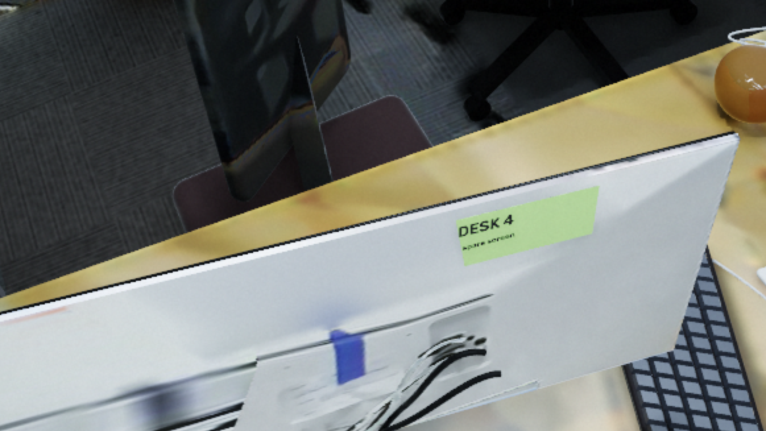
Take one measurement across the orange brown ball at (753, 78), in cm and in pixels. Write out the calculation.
Actual span ≈ 10.5 cm
Edges: (753, 45), (753, 123)
Apparent span = 123 − 45 = 78 px
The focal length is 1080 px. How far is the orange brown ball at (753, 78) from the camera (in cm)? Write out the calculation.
Distance = focal length × actual span / apparent span = 1080 × 10.5 / 78 = 145.4 cm
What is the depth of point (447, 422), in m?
1.310
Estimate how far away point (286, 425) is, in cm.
108.0
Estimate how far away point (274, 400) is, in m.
1.028
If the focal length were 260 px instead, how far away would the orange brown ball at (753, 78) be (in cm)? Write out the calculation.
Distance = focal length × actual span / apparent span = 260 × 10.5 / 78 = 35.0 cm
